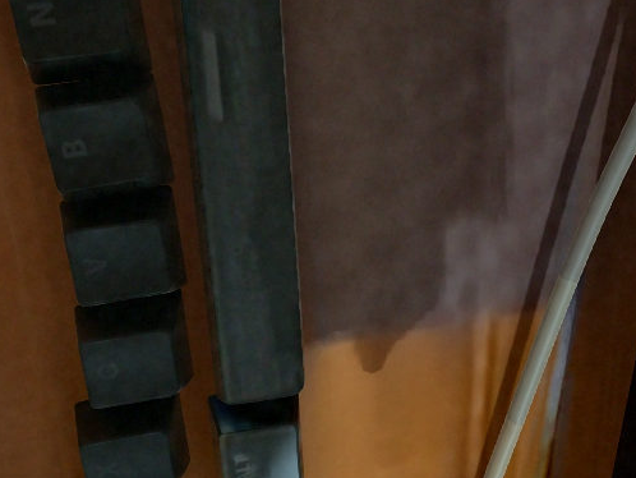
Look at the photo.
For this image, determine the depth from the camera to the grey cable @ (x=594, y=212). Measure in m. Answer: approx. 0.124 meters
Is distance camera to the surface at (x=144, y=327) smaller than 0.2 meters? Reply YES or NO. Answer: YES
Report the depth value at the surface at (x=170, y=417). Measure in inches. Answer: approx. 4.2 inches
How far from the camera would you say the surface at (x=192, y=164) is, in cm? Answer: approx. 10.4 centimeters
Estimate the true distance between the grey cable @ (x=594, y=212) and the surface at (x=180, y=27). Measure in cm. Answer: approx. 8.7 centimeters
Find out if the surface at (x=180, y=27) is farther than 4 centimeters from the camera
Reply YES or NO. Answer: YES
